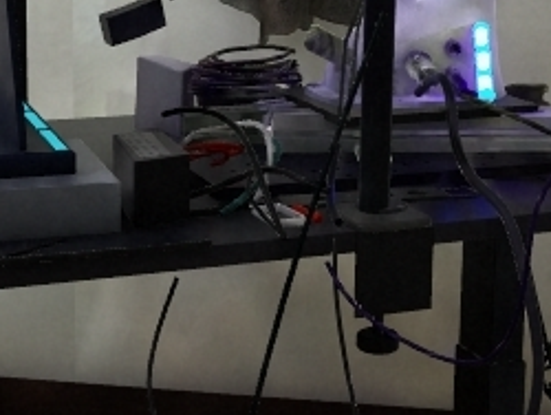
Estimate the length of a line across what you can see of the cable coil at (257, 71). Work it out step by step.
True size ≈ 11.3 cm
Opposite edges: (194, 71), (296, 71)
Size in pixels = 296 − 194 = 102 px
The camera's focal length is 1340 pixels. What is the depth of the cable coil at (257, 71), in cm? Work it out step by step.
Depth = focal length × true size ÷ size in pixels = 1340 × 11.3 ÷ 102 = 148.5 cm
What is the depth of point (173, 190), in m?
1.172
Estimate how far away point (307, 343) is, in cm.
235.3
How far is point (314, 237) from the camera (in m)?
1.141
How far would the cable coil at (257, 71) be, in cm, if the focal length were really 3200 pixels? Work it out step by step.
Depth = focal length × true size ÷ size in pixels = 3200 × 11.3 ÷ 102 = 354.5 cm
